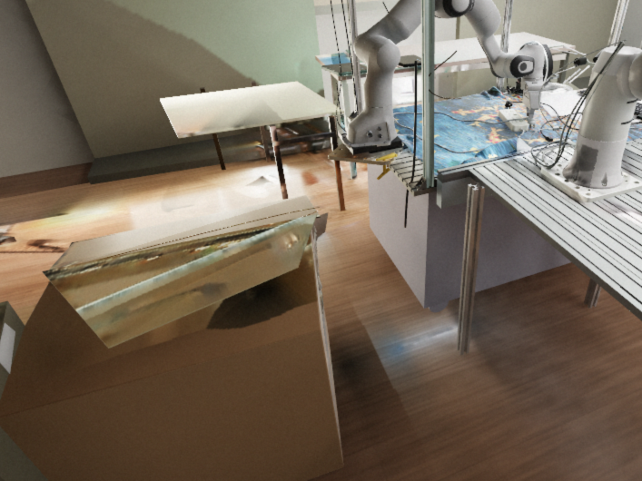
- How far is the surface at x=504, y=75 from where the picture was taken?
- about 1.68 metres
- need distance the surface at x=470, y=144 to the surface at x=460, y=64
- about 1.39 metres
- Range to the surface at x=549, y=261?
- about 1.90 metres
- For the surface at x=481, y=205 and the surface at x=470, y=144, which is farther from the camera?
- the surface at x=470, y=144
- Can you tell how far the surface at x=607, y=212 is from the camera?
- about 1.10 metres
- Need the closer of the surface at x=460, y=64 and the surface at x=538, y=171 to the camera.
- the surface at x=538, y=171
